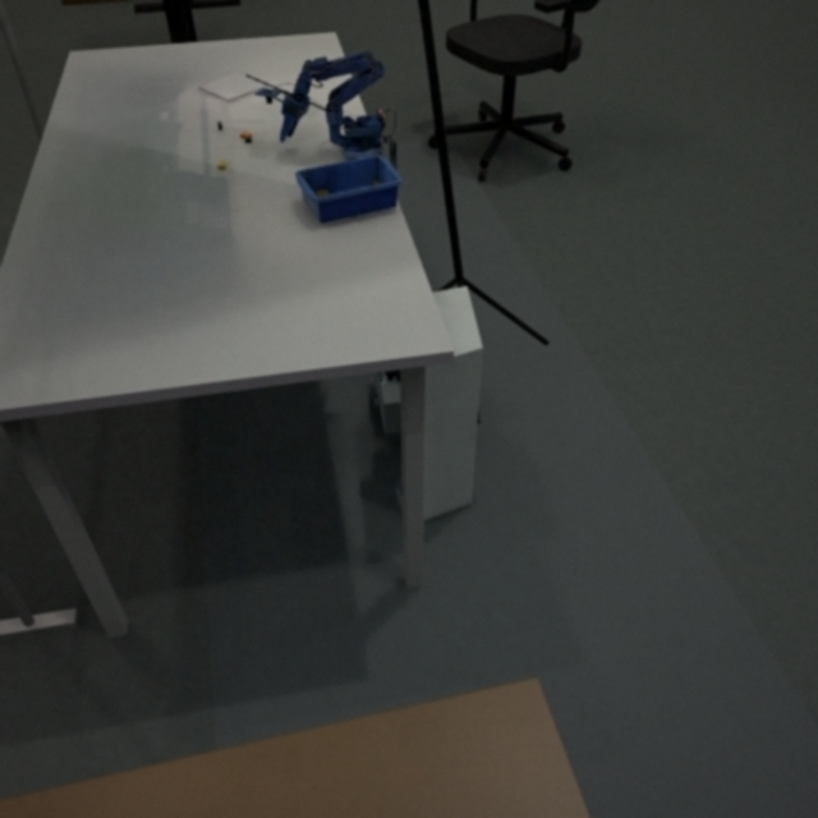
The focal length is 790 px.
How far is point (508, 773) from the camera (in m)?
0.843
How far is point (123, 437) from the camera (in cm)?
223.3
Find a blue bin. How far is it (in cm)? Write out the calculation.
Location: (345, 200)
Endpoints: (303, 198), (400, 177)
Span in the image = √((400 - 303)² + (198 - 177)²) = 99 px
True span ≈ 21.2 cm
Distance from the camera = focal length · true span / span in the image = 790 · 21.2 / 99 = 169.2 cm
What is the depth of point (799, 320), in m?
2.609
